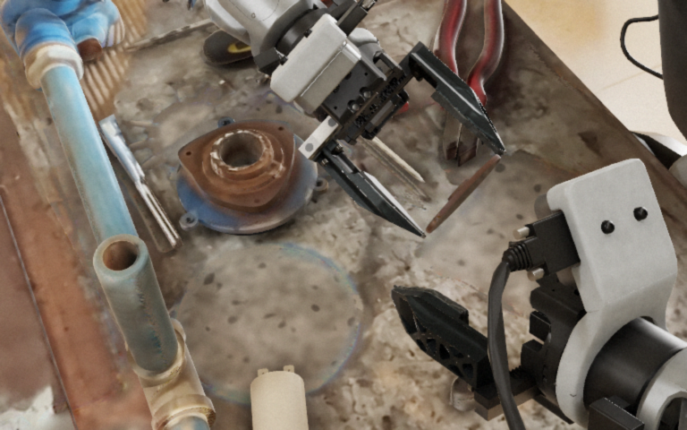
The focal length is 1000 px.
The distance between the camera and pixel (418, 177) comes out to 71.8 centimeters.
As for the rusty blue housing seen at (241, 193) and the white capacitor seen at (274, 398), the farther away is the rusty blue housing.
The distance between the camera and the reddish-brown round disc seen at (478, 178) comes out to 55.3 centimeters.
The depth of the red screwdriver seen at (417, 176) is 71.8 centimeters.
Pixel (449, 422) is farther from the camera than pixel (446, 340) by 15.4 centimeters.
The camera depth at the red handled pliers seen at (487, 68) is 77.4 centimeters.
